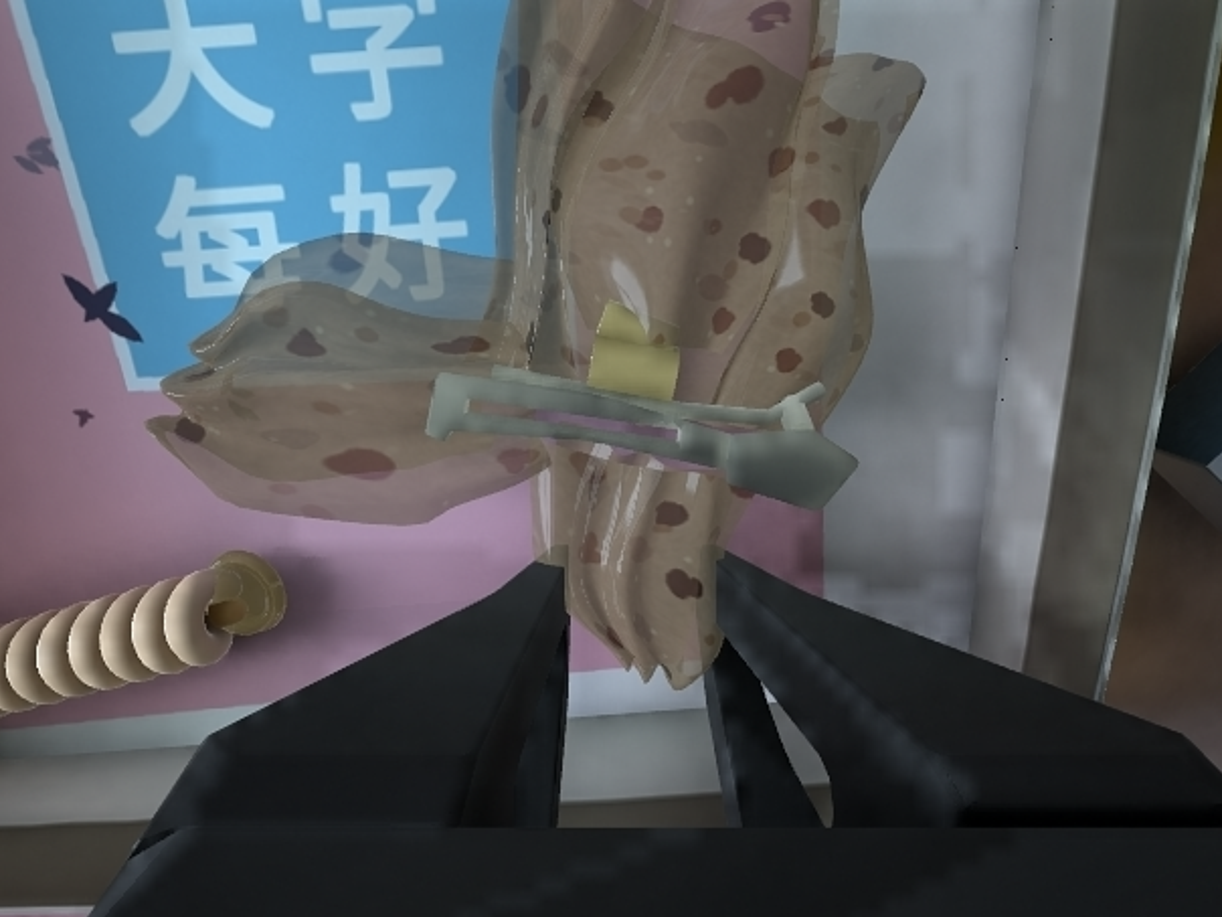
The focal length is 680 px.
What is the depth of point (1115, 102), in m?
0.096
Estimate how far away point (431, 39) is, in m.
0.111
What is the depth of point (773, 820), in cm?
9.0
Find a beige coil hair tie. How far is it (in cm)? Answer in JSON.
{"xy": [25, 650], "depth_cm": 12.3}
